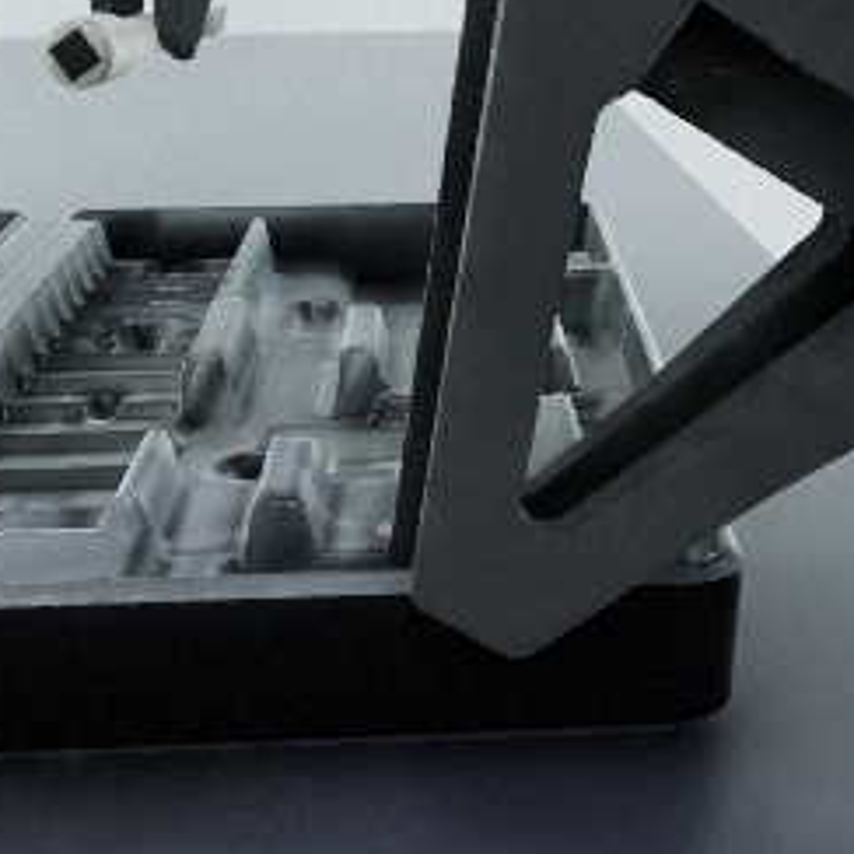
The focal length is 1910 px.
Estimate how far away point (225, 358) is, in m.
0.300
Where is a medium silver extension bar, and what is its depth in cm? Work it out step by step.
Location: (89, 47)
Endpoints: (93, 14), (111, 80)
Apparent size = sqrt((111 - 93)**2 + (80 - 14)**2) = 68 px
Real size ~ 1.1 cm
Distance = focal length * real size / apparent size = 1910 * 1.1 / 68 = 30.9 cm
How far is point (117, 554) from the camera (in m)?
0.226
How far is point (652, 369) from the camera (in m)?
0.288
